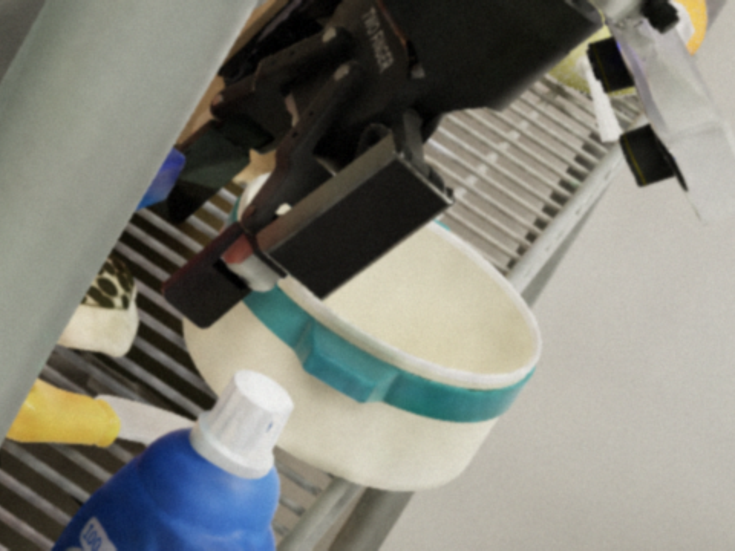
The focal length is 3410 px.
Quick one: depth of the surface at (608, 507) (m)? Answer in a sentence. -> The depth is 2.00 m.
Please tell me the depth of the surface at (267, 319) as seen from the camera. [m] Answer in a sentence. -> Its depth is about 1.21 m.
What is the direct line distance between the surface at (362, 305) and the surface at (329, 218) (m)? Tell me briefly. -> Straight line: 0.20 m.
Give me the difference in range between the surface at (349, 547) and the surface at (329, 218), the first being farther. [m] Tell me briefly. -> Estimated 0.84 m.
Depth-wise, the surface at (538, 312) or the surface at (650, 26): which comes first? Answer in a sentence. -> That would be the surface at (650, 26).
